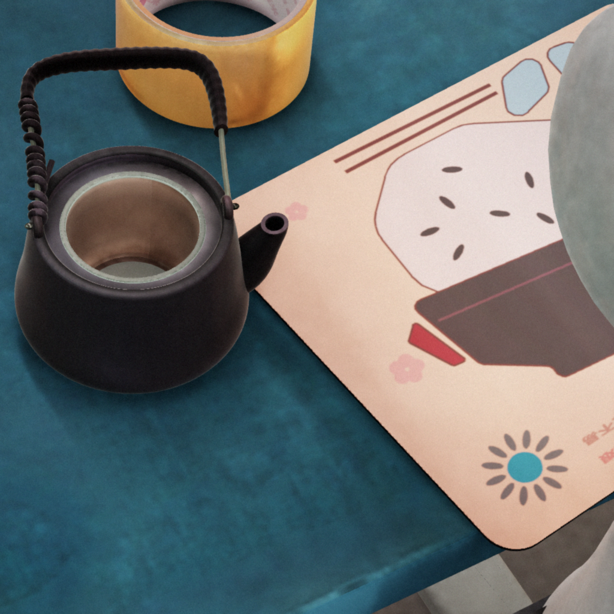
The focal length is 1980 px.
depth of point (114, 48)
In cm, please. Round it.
Approximately 80 cm.
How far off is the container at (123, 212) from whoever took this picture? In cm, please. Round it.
Approximately 81 cm.
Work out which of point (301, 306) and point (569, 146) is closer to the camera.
Point (569, 146).
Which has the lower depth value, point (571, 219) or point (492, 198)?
Point (571, 219).
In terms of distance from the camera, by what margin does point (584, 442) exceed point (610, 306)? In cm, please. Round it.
Approximately 37 cm.
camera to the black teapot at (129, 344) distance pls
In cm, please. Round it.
Approximately 77 cm.
